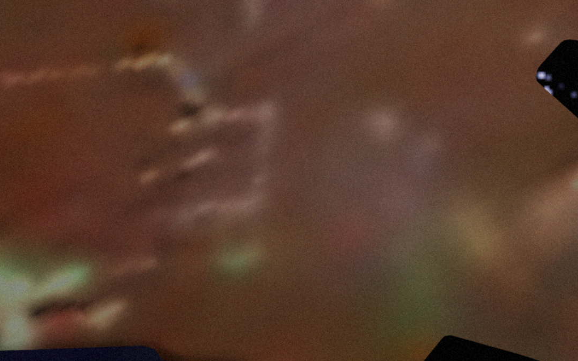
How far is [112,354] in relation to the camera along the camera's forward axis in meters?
0.65

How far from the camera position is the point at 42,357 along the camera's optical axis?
0.65m

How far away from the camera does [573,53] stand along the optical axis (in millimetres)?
479

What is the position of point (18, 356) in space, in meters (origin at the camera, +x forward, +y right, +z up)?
(0.652, -0.075, -0.049)

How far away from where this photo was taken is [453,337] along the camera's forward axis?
54.5 centimetres

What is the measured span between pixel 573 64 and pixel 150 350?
8.34 inches

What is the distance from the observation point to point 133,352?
0.65 metres

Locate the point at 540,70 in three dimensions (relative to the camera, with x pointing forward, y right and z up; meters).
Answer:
(0.474, 0.051, 0.022)

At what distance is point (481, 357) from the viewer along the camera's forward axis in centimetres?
54.2

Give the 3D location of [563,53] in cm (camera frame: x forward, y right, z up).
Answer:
(47.9, 5.6, 2.6)

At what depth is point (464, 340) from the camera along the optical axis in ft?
1.79

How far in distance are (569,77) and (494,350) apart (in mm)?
96

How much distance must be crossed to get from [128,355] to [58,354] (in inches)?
0.78

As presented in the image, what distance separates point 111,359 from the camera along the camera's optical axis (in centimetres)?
64.8

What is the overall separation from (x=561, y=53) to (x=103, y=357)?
0.707 feet

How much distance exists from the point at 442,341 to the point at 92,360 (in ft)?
0.46

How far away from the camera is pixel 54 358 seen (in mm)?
651

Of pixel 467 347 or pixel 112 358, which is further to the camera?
pixel 112 358
